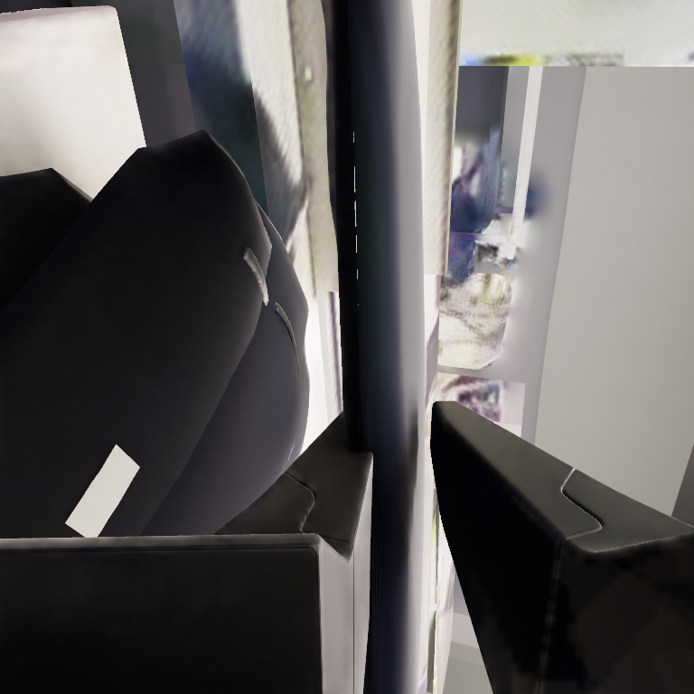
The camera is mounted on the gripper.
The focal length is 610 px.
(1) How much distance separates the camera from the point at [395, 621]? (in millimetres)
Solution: 93
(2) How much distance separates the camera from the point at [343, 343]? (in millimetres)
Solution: 84
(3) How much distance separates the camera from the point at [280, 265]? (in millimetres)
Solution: 353
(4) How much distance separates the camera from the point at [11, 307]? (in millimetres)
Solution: 191
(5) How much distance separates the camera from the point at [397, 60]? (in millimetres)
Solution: 85
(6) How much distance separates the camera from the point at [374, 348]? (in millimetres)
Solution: 82
